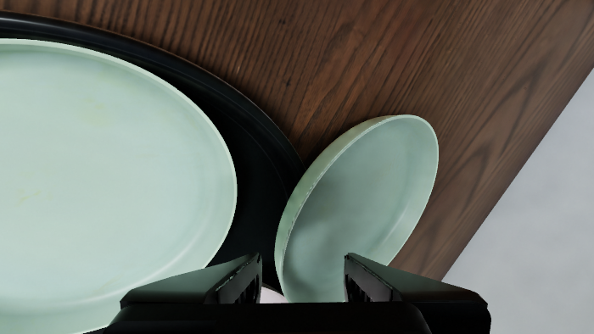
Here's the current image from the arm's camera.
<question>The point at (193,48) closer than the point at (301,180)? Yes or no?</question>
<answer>yes</answer>
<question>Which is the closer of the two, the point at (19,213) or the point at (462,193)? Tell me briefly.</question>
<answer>I'd say the point at (19,213).</answer>
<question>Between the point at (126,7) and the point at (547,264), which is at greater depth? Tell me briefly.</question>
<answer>The farther one is the point at (547,264).</answer>
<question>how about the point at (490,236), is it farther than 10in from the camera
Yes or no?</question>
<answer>yes</answer>
